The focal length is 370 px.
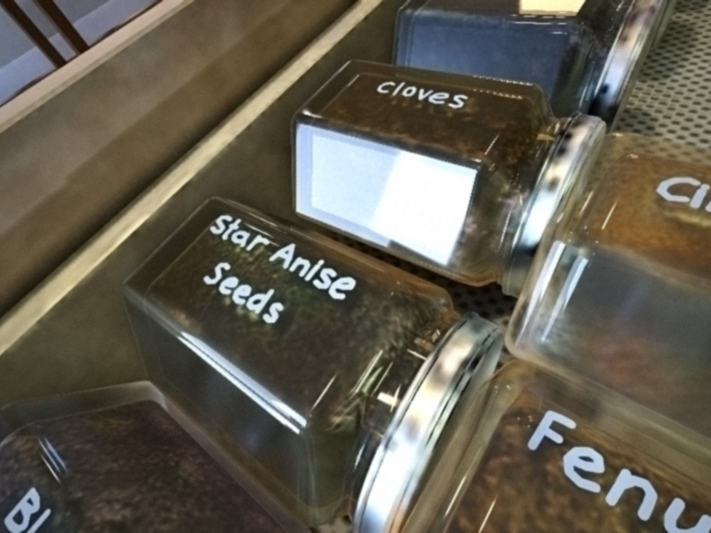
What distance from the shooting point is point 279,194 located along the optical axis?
0.503ft

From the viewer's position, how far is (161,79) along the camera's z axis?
11.7 centimetres

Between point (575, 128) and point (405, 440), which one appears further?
point (575, 128)

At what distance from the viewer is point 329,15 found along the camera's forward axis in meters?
0.160

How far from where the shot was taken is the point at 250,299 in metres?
0.094

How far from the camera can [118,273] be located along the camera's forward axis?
11.3cm

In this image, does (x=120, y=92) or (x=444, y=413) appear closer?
(x=444, y=413)

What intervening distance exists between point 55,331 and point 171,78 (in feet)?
0.270

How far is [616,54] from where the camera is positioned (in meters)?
0.131

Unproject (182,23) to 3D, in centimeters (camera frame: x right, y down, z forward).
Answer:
(-5.3, -7.5, 11.6)

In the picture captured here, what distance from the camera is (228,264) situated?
0.103m

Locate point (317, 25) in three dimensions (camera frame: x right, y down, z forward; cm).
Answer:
(-1.6, -10.1, 15.7)

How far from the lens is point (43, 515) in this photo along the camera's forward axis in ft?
0.251

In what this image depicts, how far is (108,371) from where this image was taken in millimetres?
122

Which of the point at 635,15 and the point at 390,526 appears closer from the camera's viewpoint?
the point at 390,526

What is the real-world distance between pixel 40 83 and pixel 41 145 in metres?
0.018

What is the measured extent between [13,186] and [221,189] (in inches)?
2.09

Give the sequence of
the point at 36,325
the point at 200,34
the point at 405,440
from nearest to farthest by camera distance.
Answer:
the point at 405,440 → the point at 36,325 → the point at 200,34

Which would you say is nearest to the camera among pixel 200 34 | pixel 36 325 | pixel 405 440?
pixel 405 440

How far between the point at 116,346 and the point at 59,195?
4.8 centimetres

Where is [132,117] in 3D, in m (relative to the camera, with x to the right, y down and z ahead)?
(-0.067, -0.045, 0.115)

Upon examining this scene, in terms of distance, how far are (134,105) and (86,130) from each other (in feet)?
0.051

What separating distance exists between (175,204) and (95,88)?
36 mm
